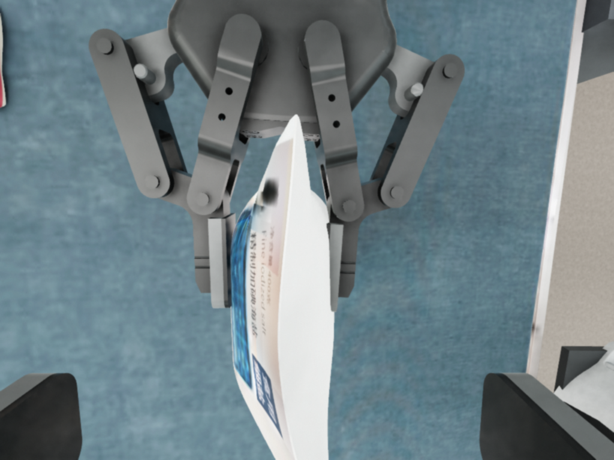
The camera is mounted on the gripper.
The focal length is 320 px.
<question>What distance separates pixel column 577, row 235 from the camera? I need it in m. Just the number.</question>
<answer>1.14</answer>
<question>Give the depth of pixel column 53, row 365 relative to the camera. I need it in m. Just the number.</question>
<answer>0.33</answer>
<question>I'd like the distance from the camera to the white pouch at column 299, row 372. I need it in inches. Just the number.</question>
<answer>4</answer>
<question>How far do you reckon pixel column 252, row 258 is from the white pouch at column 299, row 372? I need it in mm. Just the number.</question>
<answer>36</answer>
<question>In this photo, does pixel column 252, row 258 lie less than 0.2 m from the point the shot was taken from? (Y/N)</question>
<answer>Y</answer>
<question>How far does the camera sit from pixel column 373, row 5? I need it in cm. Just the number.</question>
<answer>11</answer>
